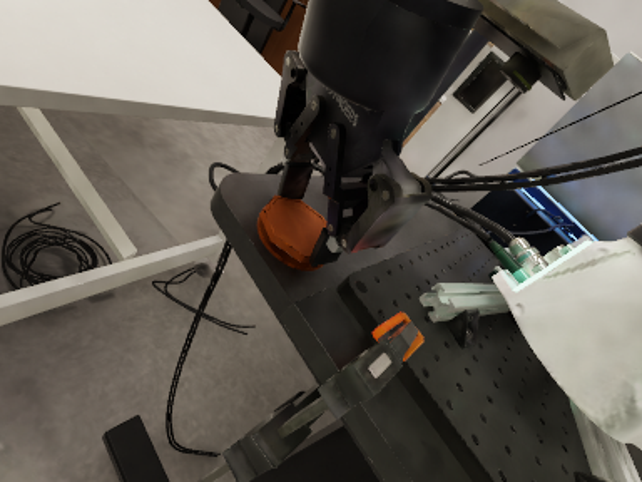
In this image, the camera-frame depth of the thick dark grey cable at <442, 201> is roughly forty-four centimetres.
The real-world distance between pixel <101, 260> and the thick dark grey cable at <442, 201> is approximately one hundred eight centimetres.
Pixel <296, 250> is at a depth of twenty-four centimetres.
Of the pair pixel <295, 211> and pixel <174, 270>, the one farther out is pixel <174, 270>.
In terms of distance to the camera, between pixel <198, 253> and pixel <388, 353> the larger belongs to pixel <198, 253>.
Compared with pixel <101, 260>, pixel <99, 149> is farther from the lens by thirty centimetres.
